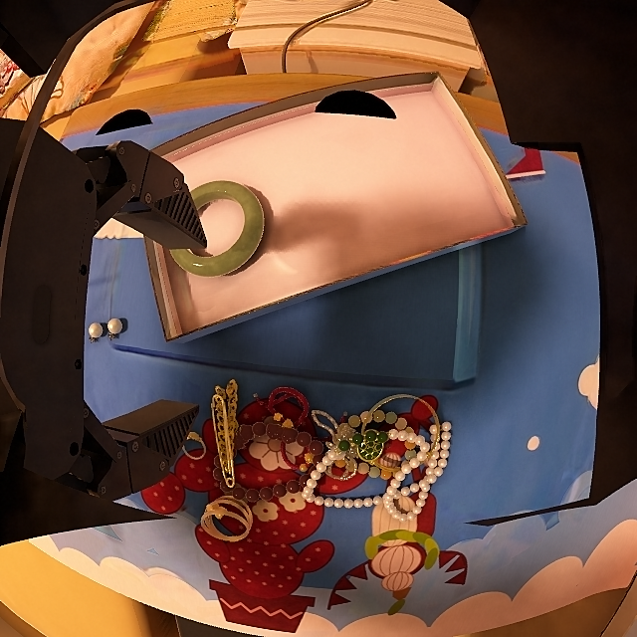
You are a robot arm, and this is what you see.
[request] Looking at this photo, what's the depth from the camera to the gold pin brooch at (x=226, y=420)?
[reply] 8.8 in
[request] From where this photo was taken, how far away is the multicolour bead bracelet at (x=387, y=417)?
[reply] 8.9 in
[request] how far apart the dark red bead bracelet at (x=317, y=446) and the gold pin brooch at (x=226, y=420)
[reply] 2.7 in
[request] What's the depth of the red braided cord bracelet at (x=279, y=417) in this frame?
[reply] 9.1 in
